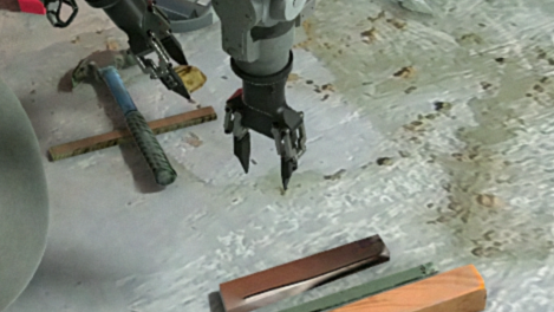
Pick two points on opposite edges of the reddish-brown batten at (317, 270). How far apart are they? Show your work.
True size ≈ 23.2 cm
Opposite edges: (222, 302), (387, 247)
Apparent size = √((387 − 222)² + (302 − 247)²) = 174 px
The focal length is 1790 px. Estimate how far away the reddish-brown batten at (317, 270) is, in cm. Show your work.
Depth = focal length × true size ÷ apparent size = 1790 × 23.2 ÷ 174 = 238.7 cm
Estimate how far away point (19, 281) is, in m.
2.185
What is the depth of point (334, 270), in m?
2.319
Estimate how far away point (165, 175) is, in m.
2.395
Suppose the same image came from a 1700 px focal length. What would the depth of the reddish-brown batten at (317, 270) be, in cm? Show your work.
Depth = focal length × true size ÷ apparent size = 1700 × 23.2 ÷ 174 = 226.7 cm
